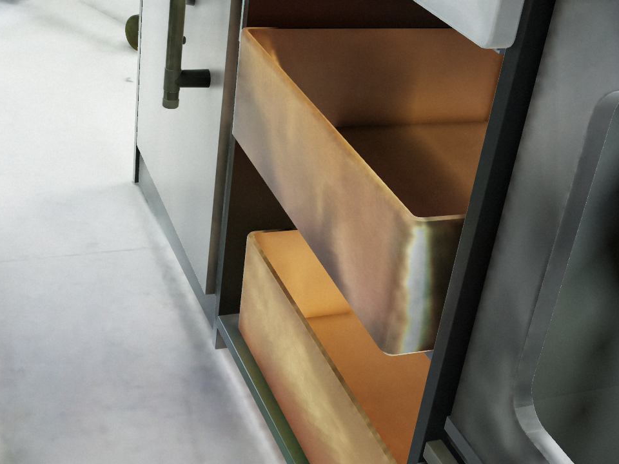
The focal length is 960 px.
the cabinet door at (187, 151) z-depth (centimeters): 89.6
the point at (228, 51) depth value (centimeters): 75.5
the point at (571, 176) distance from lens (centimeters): 41.1
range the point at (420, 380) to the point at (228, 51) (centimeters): 31.8
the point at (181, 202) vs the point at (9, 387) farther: point at (181, 202)
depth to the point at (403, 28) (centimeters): 76.5
